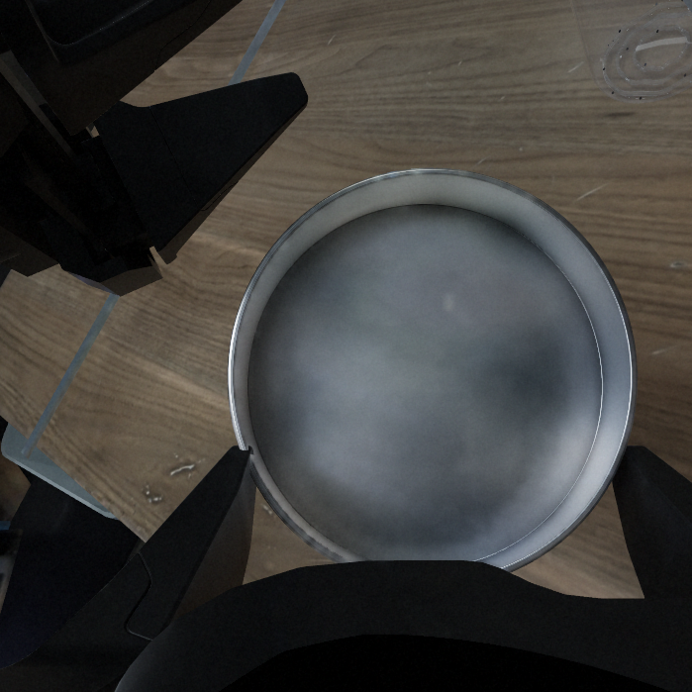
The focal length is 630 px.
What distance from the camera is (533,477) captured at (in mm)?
136

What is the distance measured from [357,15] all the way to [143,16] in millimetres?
447

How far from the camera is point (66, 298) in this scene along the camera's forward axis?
1.944 ft

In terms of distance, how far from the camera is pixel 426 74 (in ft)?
1.427

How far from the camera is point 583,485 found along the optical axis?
13.0cm

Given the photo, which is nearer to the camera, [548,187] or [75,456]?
[548,187]

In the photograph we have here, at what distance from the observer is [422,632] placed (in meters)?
0.016

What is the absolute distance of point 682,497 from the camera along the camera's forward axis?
0.108 meters

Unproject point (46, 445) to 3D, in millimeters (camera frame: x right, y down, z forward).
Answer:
(-243, 82, 510)

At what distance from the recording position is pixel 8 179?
7.45 inches

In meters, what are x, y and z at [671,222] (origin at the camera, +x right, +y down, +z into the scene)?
(0.149, -0.056, 0.291)

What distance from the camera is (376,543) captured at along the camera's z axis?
0.134m

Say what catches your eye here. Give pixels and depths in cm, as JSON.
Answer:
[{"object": "jar lid", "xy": [452, 396], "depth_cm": 14.1}]

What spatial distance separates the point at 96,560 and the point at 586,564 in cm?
162.3

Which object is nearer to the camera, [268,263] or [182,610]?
[182,610]

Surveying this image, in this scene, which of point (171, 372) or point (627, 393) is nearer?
point (627, 393)

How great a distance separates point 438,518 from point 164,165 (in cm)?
15.5

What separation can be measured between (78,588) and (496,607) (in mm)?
1825
